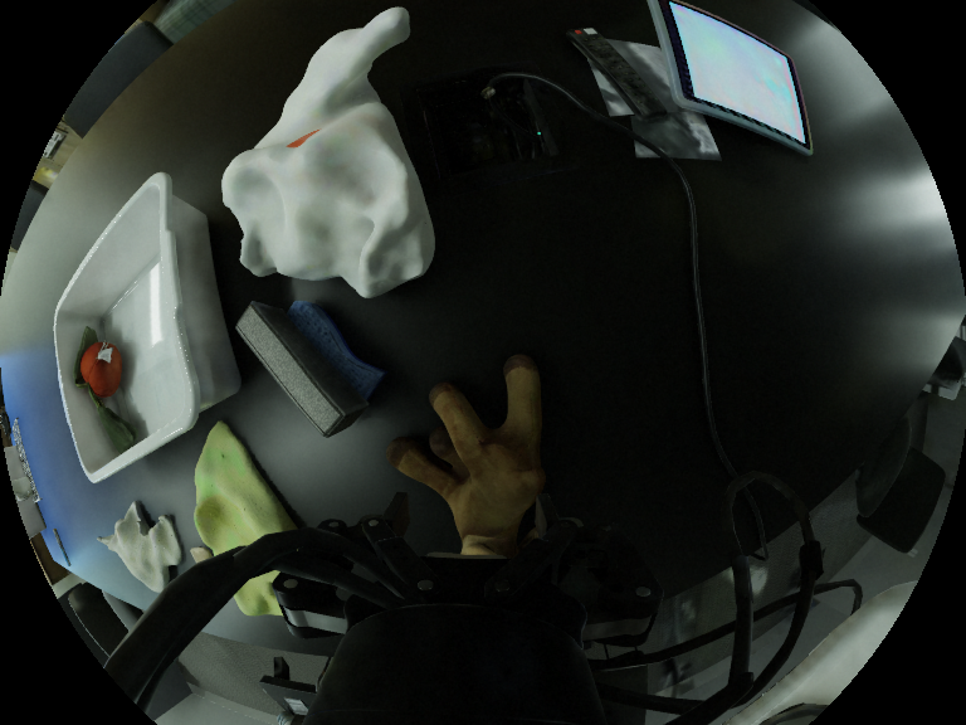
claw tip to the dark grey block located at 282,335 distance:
0.184 m
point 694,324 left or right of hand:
right
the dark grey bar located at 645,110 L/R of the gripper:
right
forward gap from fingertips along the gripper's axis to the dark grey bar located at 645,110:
0.088 m
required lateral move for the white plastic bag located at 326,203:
left
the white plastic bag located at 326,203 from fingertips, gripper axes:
0.107 m left, 0.201 m up and 0.019 m forward
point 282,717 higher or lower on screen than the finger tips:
lower
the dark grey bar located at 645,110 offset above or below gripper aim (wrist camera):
0.361 m up
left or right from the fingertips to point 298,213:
left
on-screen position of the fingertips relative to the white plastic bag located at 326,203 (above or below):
below
